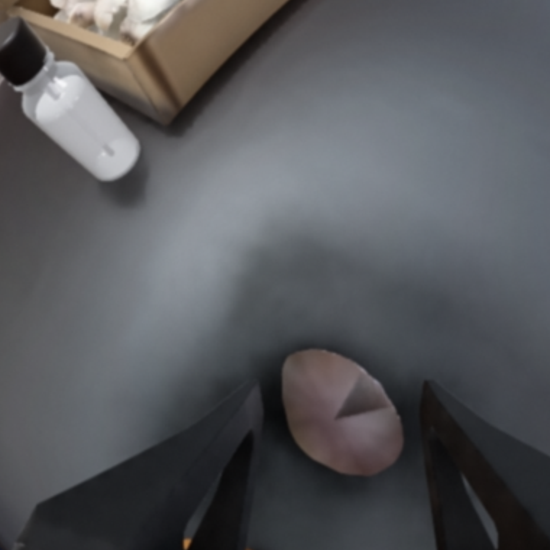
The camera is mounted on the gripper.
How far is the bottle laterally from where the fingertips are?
Something like 8.8cm to the left.
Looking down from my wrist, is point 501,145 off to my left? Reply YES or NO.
NO
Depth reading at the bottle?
Approximately 10.9cm.
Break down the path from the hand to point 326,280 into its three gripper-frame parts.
Go 0.5cm to the left, 2.3cm up and 3.2cm forward.
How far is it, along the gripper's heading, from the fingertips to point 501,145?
6.5cm more.
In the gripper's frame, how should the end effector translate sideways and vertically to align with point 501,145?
To center point 501,145 on the tool axis, the gripper moves 6.4cm to the right and 6.7cm up.
